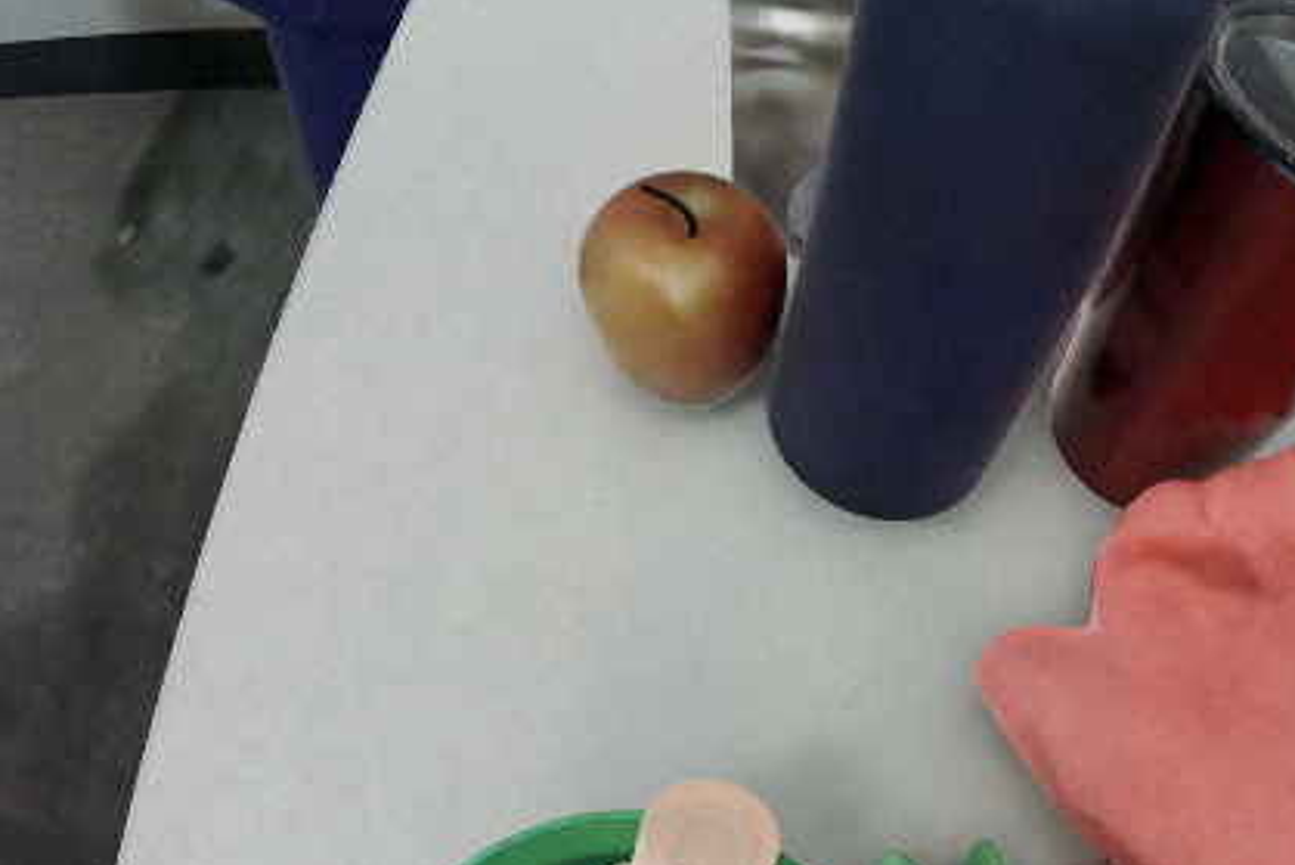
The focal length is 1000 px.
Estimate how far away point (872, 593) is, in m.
0.269
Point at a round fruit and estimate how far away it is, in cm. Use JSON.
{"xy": [676, 286], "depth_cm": 26.7}
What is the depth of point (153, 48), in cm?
174.9
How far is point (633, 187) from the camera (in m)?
0.287
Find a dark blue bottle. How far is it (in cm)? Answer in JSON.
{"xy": [949, 227], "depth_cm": 19.1}
